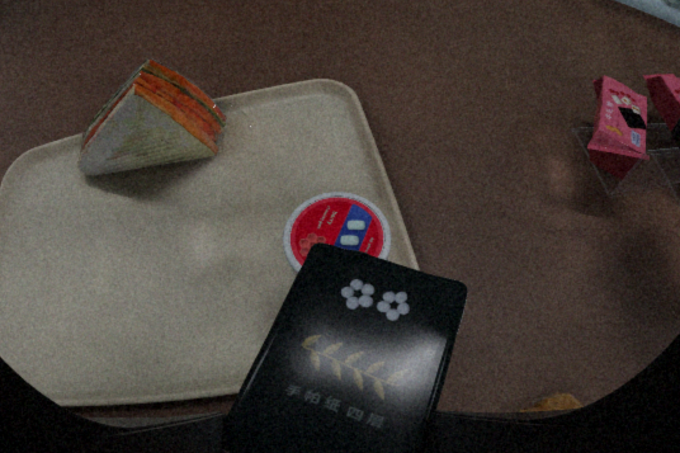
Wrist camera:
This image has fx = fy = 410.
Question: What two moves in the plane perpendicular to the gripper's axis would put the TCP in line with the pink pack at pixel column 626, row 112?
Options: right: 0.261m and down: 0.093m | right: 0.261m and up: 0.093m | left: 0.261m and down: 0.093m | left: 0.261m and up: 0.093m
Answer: right: 0.261m and up: 0.093m

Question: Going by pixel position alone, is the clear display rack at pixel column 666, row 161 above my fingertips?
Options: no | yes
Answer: yes

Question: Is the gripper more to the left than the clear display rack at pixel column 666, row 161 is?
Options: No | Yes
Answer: Yes

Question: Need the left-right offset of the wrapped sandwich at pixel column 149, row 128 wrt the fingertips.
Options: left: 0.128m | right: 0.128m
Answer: left: 0.128m

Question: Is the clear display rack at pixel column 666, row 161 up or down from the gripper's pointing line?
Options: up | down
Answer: up

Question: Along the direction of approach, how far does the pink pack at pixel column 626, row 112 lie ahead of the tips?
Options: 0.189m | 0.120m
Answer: 0.189m

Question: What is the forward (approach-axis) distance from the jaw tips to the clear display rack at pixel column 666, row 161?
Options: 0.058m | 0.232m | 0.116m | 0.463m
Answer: 0.116m

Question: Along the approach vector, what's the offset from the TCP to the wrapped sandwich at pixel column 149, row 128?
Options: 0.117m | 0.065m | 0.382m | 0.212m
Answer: 0.212m

